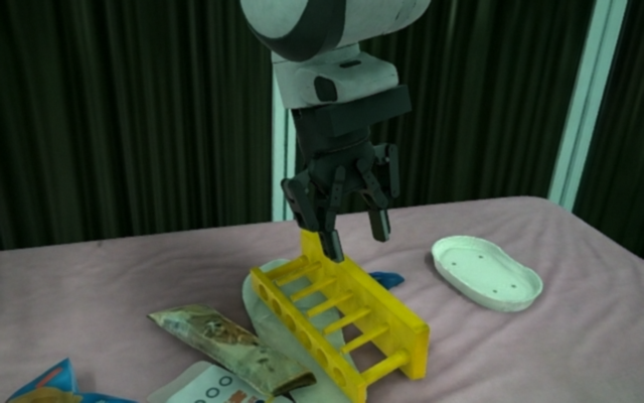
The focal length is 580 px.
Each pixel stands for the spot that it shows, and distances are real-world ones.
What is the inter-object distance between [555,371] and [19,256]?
0.705m

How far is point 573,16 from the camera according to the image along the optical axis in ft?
3.690

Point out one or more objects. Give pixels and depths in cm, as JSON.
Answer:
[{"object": "yellow plastic rack", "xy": [373, 298], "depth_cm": 62.9}, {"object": "white plastic tray", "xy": [486, 274], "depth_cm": 80.1}, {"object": "brown snack bag", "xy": [203, 322], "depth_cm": 65.1}]

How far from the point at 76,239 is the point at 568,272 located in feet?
2.803

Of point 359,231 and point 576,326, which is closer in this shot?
point 576,326

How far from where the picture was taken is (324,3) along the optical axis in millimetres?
408

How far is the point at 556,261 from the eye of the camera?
2.808 feet

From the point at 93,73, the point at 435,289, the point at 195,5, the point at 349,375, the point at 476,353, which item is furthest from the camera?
the point at 195,5

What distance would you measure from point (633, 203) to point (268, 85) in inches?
33.42

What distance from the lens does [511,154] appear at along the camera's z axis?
1.265 m

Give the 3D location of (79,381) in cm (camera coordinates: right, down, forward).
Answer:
(-24.9, 18.5, 60.0)

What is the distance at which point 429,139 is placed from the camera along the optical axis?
1.291 meters

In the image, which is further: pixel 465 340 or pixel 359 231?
pixel 359 231

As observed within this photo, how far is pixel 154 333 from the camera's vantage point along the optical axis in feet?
2.205

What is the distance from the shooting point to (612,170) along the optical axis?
1246 mm

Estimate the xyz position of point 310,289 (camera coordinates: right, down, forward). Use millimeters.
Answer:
(-13, 101, 669)

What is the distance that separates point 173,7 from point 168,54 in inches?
3.38

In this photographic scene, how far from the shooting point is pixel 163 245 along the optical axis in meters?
0.850
